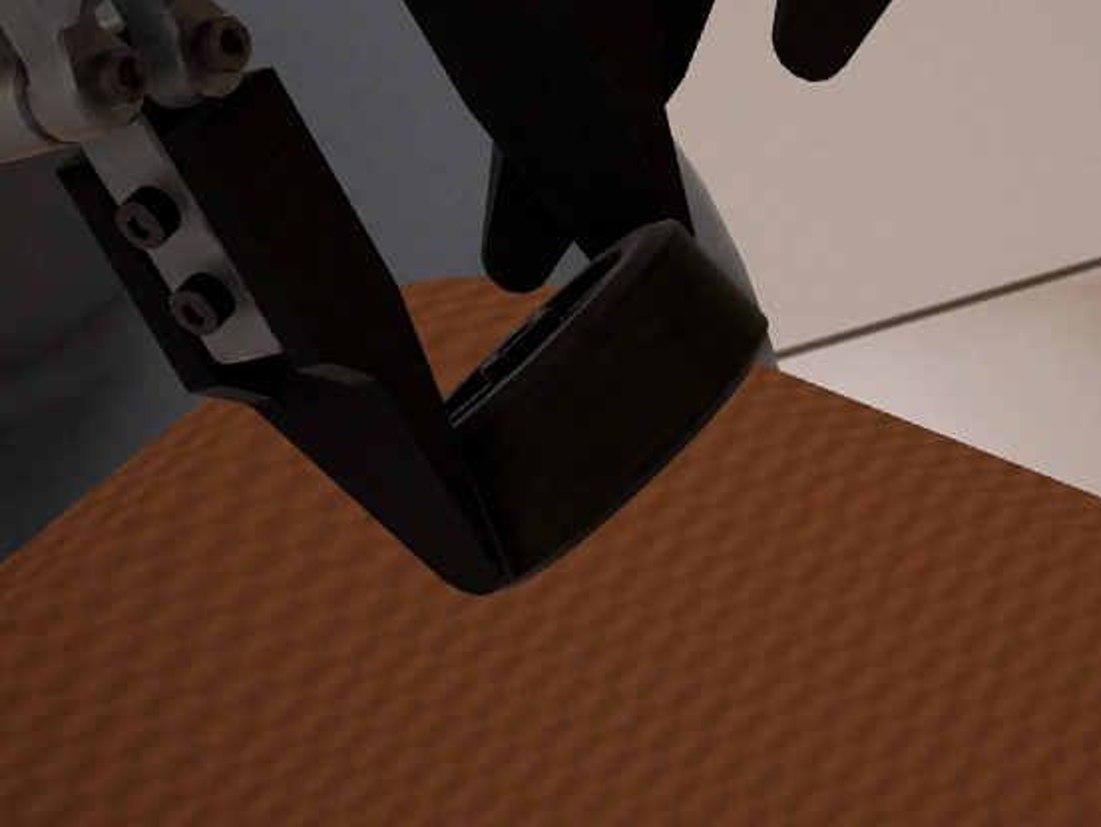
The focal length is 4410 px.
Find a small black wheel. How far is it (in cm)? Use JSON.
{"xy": [634, 403], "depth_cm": 43.4}
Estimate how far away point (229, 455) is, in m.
0.726
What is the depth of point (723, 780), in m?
0.658
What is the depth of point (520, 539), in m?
0.437
